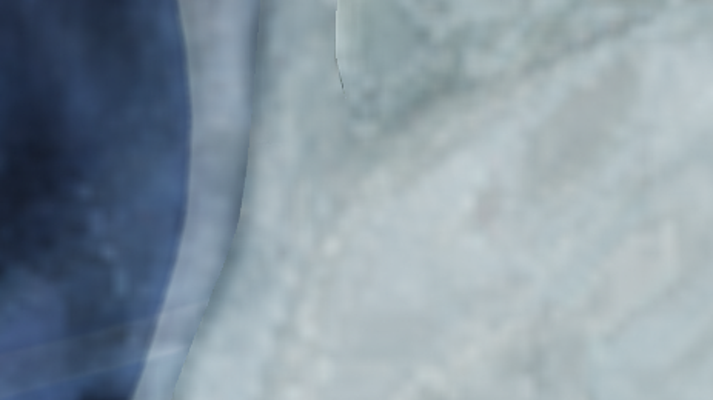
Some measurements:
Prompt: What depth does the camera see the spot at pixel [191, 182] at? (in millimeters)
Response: About 137 mm from the camera.

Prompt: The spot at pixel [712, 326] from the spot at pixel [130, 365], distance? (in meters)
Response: roughly 0.06 m

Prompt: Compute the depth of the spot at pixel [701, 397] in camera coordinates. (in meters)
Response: Approximately 0.14 m.

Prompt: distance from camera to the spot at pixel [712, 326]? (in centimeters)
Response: The spot at pixel [712, 326] sits about 14 cm away.

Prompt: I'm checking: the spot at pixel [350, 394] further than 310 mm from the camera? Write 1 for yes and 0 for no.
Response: 0

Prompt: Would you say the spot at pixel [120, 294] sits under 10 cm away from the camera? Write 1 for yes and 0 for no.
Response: 0

